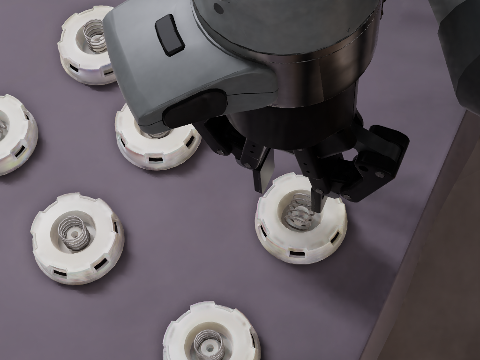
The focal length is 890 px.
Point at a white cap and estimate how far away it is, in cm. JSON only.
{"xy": [48, 258], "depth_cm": 61.7}
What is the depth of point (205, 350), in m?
0.586
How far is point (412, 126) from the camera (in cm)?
66.5
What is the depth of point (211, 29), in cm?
39.3
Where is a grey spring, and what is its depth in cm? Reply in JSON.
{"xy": [216, 336], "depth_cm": 58.8}
